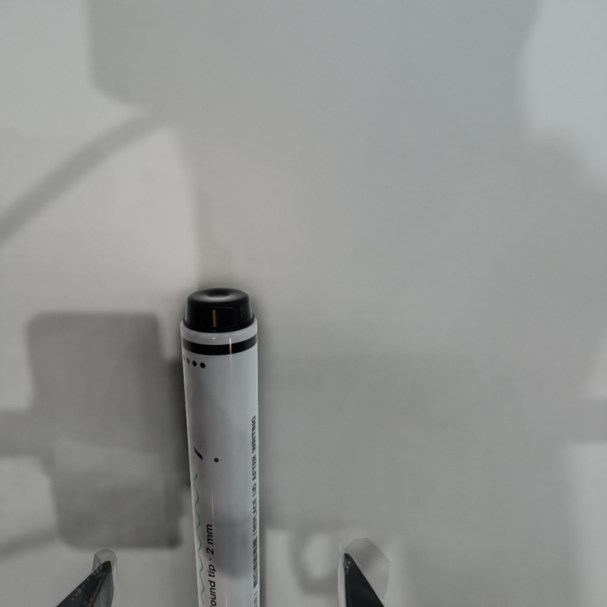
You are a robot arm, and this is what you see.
The marker @ (229, 562) appears at a camera distance of 10.8 cm.
The depth at pixel (230, 514) is 10.5 cm.
Looking through the camera, pixel (241, 584) is about 11.2 cm away.
The estimated depth of pixel (243, 419) from the camera is 10.0 cm.
The Euclidean distance from pixel (243, 419) to the marker @ (229, 562) measures 3.5 cm.
In camera coordinates, pixel (225, 292) has a depth of 10.0 cm.
The straight-line distance between pixel (241, 584) and pixel (230, 514) is 2.0 cm.
